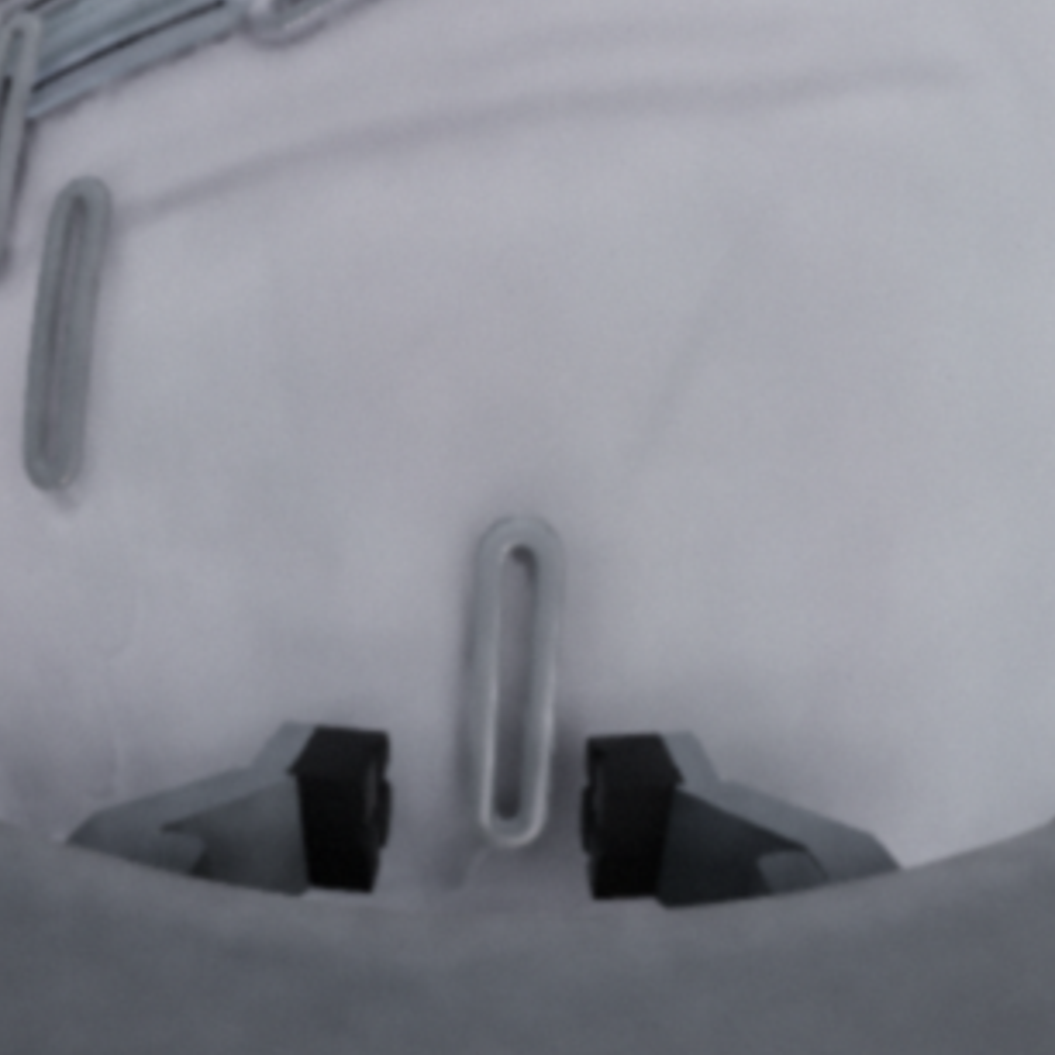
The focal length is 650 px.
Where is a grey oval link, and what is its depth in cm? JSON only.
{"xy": [522, 529], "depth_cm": 9.7}
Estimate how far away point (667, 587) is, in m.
0.10
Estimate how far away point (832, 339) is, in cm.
9.8
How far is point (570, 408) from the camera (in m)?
0.10
